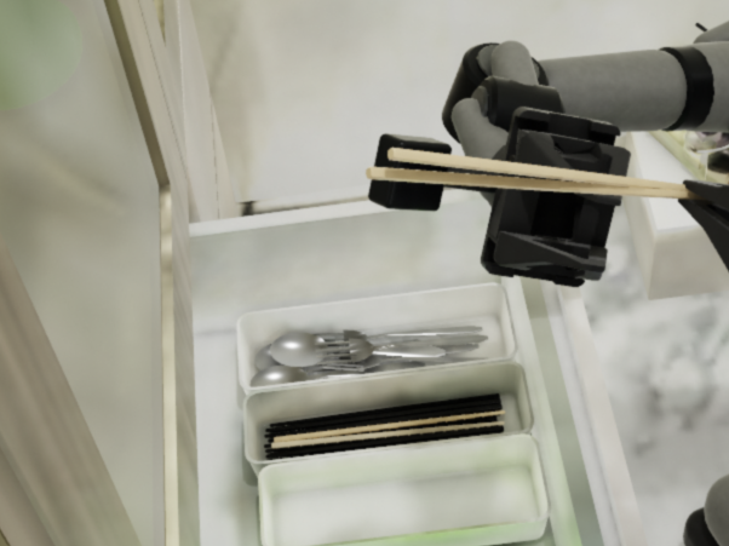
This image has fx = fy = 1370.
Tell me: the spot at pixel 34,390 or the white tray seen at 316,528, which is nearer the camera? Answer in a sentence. Comparing the spot at pixel 34,390 with the white tray seen at 316,528, the nearer to the camera is the spot at pixel 34,390.
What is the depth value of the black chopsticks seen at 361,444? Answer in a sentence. From the viewpoint of this photo, the black chopsticks seen at 361,444 are 1.34 metres away.
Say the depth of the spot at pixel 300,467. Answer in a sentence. The spot at pixel 300,467 appears at a camera distance of 1.30 metres.
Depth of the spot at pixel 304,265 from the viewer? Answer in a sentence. Judging by eye, the spot at pixel 304,265 is 1.39 metres from the camera.
